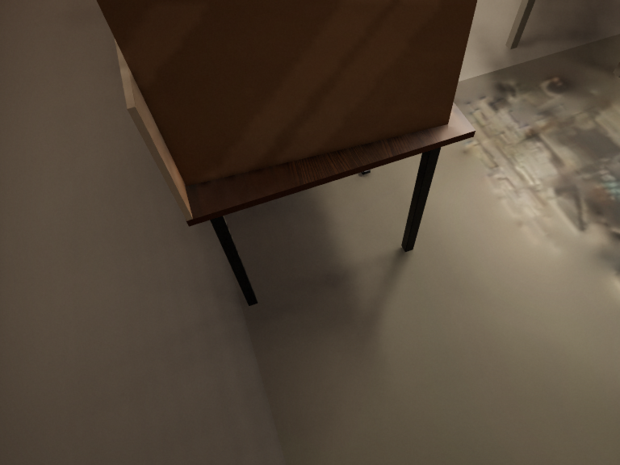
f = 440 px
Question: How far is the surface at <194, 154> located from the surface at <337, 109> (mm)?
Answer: 393 millimeters

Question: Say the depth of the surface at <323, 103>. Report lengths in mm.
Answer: 1121 millimeters

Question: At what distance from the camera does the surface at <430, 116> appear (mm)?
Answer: 1263 millimeters

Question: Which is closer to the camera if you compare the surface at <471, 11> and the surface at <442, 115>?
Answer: the surface at <471, 11>

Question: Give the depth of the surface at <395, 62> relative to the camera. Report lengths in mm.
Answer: 1071 millimeters

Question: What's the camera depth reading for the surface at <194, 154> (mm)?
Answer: 1152 millimeters

